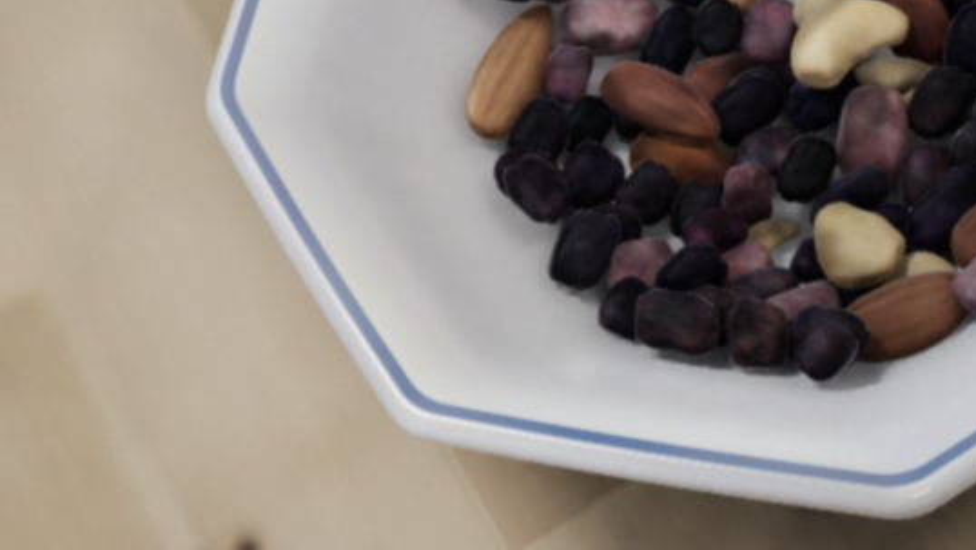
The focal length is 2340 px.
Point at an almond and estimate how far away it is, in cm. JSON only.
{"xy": [661, 91], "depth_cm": 36.7}
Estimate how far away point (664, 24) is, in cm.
38.0
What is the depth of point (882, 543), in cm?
34.2
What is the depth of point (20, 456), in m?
0.383
